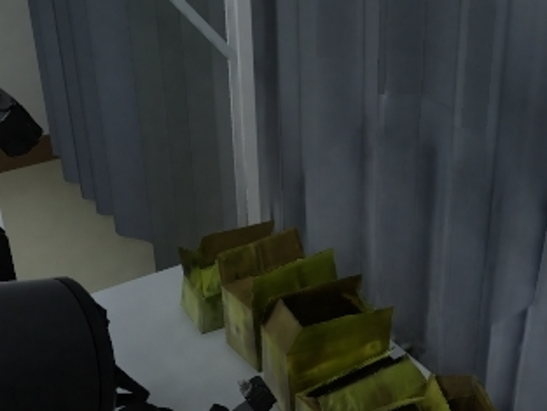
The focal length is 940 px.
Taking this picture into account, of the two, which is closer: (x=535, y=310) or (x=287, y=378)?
(x=535, y=310)

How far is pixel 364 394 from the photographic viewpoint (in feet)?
4.090

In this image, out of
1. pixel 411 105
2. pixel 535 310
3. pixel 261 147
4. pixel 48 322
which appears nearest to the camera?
pixel 48 322

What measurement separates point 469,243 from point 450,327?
0.152 meters

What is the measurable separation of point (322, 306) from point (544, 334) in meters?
0.343

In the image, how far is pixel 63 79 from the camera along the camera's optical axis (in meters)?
2.841

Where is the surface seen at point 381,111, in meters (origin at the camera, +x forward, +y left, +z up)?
(1.405, -0.163, 0.142)

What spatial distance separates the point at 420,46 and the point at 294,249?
39.0cm

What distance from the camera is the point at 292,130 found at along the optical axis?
168.1 centimetres

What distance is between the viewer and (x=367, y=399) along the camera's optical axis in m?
1.245

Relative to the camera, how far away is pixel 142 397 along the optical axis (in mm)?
1139

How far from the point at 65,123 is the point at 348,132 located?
150.5 centimetres

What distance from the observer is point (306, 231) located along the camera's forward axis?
1722mm

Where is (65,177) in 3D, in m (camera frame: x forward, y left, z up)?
(3.009, 0.643, 0.085)

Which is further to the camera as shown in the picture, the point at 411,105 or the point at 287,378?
the point at 411,105

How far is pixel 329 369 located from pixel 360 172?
43.3 cm

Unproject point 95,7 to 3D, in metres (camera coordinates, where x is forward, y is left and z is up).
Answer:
(2.388, 0.435, 0.485)

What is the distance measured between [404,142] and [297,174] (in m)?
0.325

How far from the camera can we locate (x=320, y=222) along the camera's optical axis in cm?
168.7

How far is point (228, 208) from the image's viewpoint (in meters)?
2.001

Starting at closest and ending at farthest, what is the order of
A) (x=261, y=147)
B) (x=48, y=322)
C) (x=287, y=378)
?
(x=48, y=322)
(x=287, y=378)
(x=261, y=147)

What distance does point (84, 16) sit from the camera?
8.311ft
